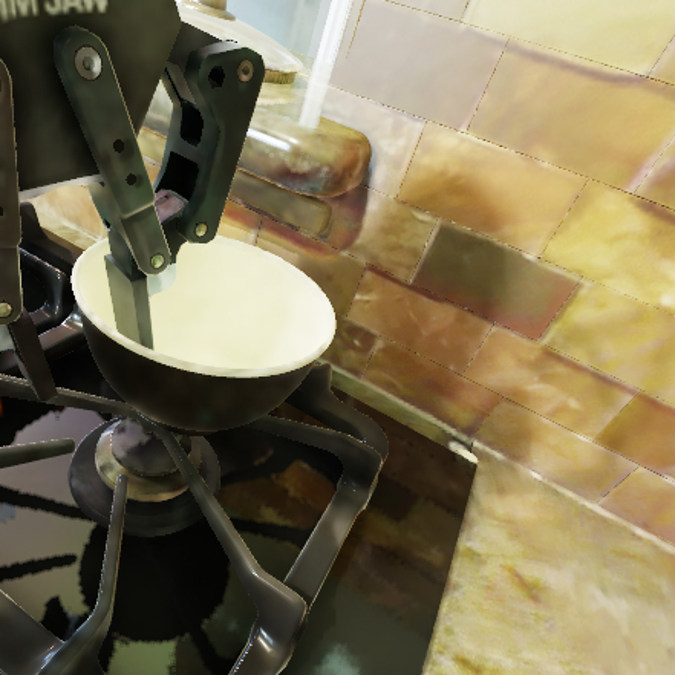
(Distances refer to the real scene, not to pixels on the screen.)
range the spot at pixel <316, 450> to the spot at pixel <141, 507>	127 mm
range the spot at pixel <129, 495> to the spot at pixel <146, 657>	77 mm
range the spot at pixel <348, 614> to the spot at pixel <340, 629>	10 mm
the spot at pixel <348, 614> camera range	229 mm
